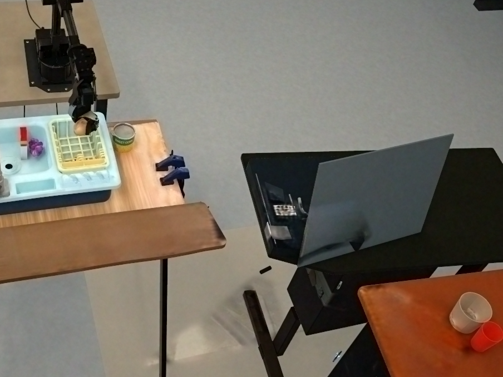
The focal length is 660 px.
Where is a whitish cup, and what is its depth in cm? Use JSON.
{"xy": [469, 302], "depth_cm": 169.2}
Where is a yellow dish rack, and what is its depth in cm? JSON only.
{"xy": [97, 163], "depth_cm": 168.1}
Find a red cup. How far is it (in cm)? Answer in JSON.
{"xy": [493, 335], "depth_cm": 163.2}
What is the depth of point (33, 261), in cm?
144.3
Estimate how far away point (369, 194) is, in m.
1.75
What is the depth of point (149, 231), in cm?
154.9
